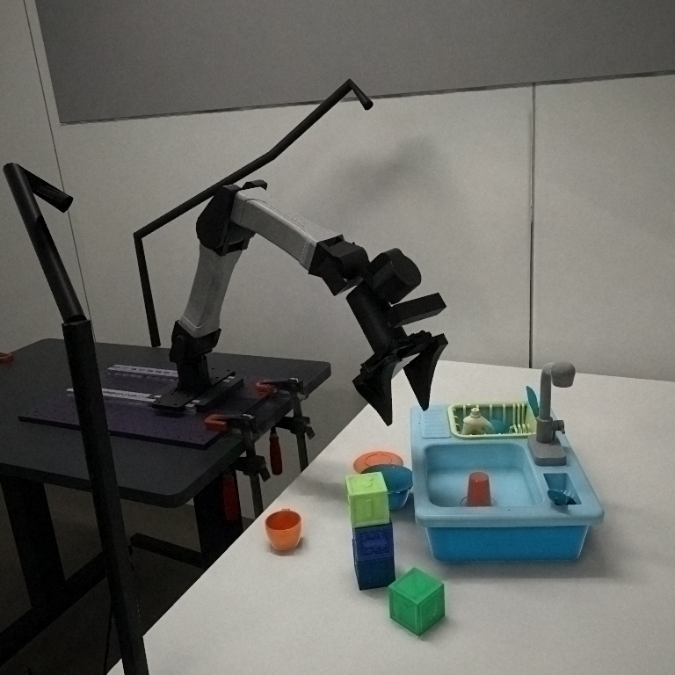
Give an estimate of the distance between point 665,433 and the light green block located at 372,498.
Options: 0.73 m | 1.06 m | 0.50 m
0.73 m
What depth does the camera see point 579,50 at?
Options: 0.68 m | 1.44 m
1.44 m
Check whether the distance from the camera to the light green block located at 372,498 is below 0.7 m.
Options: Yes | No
No
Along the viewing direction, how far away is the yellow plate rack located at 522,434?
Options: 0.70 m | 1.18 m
1.18 m
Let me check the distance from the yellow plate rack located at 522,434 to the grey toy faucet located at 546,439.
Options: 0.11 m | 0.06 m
0.06 m
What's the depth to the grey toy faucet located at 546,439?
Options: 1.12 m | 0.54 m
1.12 m
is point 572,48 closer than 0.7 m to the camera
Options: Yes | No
No
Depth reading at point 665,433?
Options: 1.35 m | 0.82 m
1.35 m
